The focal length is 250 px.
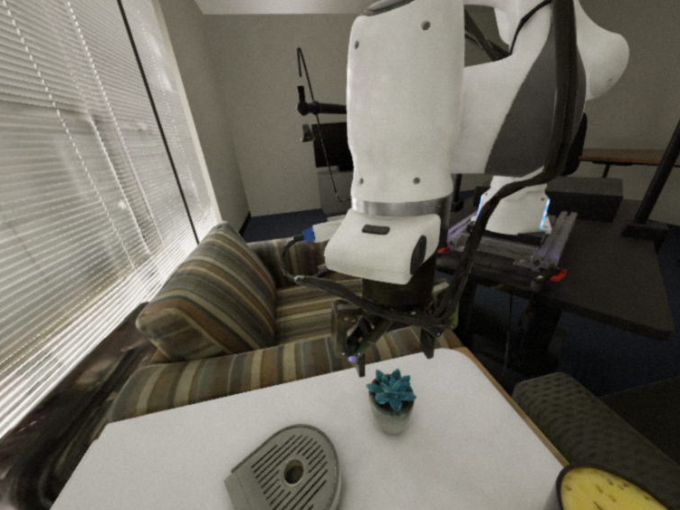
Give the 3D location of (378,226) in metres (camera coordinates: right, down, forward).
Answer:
(0.028, -0.021, 0.183)

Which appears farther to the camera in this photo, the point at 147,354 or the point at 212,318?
the point at 147,354

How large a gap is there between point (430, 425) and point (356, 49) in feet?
1.43

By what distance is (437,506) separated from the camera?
272 mm

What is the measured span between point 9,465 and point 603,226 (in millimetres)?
1661

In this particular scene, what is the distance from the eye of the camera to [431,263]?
8.76 inches

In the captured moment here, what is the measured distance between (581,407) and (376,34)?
0.60 m

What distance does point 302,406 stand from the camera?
38.4cm

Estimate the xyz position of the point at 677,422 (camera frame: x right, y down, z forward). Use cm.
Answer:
(73.1, 36.3, 53.8)

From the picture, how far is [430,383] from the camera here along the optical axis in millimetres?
404

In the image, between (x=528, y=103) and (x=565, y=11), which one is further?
(x=528, y=103)

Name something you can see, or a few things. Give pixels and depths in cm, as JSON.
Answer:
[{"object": "blue succulent", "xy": [389, 388], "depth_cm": 32.8}]

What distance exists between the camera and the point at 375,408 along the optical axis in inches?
12.75

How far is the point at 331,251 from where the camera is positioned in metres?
0.18

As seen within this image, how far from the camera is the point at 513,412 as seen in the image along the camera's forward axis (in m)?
0.35

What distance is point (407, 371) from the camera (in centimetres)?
42.6

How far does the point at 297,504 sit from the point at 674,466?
0.50 m

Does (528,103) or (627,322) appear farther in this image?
(627,322)
